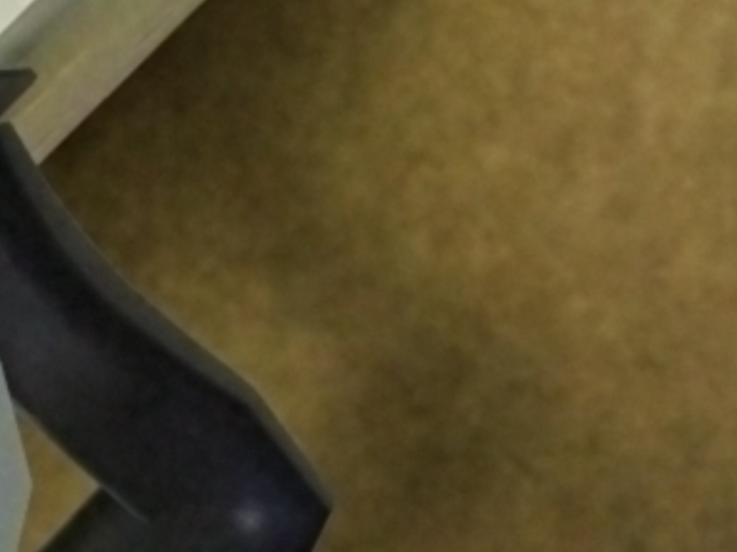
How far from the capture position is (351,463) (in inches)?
15.54

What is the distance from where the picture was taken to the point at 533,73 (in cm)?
37.6

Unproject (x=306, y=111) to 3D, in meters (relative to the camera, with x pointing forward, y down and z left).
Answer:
(0.381, -0.037, 0.014)

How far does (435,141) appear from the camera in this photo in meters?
0.380

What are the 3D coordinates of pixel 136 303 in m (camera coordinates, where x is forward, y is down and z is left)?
(0.251, 0.004, 0.034)

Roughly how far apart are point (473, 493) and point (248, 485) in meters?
0.158

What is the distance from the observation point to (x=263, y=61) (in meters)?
0.379

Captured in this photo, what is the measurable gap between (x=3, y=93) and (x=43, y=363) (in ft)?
0.135

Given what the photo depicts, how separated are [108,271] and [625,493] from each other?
17.7cm

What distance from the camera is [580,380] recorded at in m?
0.388

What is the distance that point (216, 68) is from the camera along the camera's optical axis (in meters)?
0.380

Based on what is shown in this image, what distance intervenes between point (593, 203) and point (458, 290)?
0.120ft

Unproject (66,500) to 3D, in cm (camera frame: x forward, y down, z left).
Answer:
(40.0, 5.2, 7.0)

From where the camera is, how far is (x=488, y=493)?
39.4cm

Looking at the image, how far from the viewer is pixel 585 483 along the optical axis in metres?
0.393

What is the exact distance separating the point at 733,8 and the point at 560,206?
5.8cm

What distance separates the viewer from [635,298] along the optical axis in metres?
0.384
